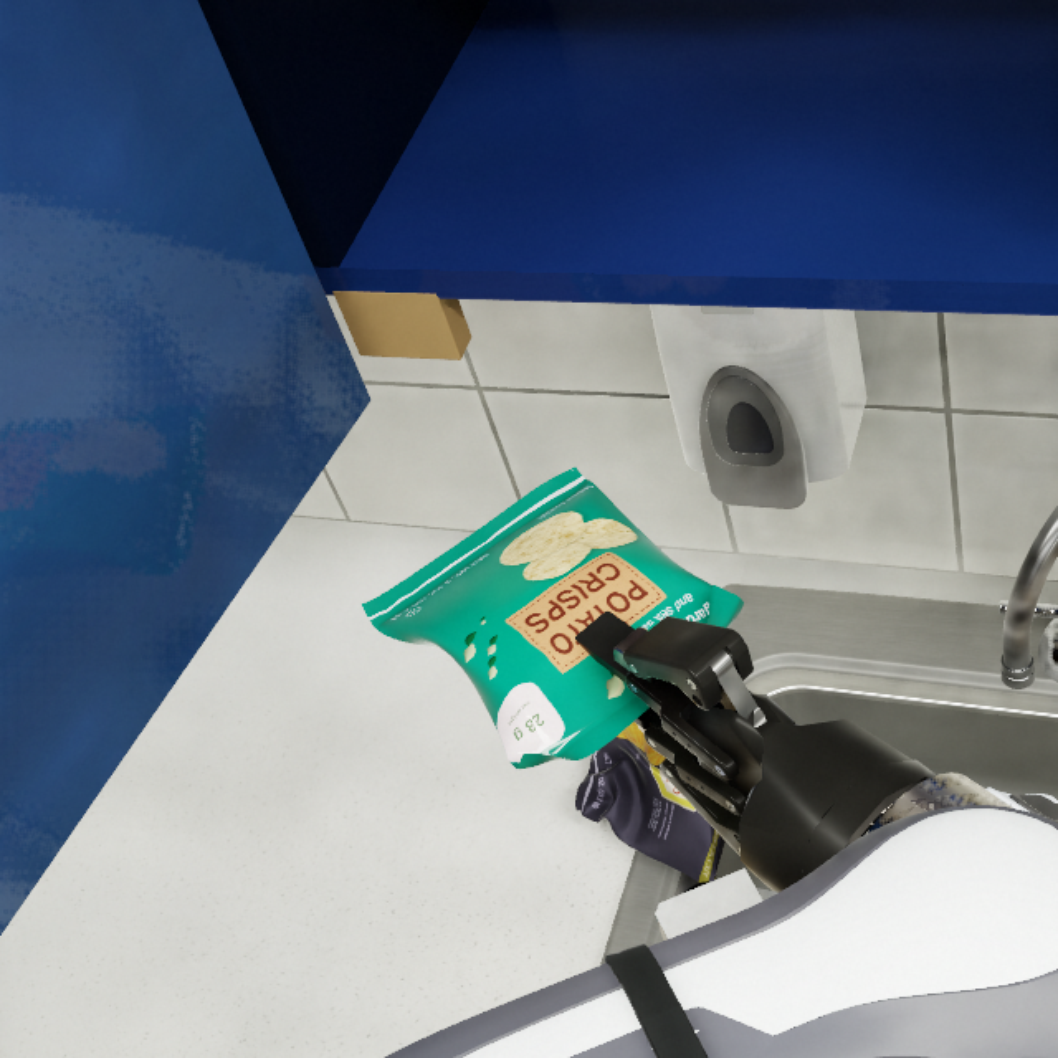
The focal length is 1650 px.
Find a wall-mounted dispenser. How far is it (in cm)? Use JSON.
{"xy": [767, 473], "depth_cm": 124.6}
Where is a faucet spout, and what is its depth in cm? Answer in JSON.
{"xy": [1035, 561], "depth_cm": 105.8}
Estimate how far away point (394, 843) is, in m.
1.40
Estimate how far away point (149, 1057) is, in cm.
131.7
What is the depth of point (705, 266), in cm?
79.0
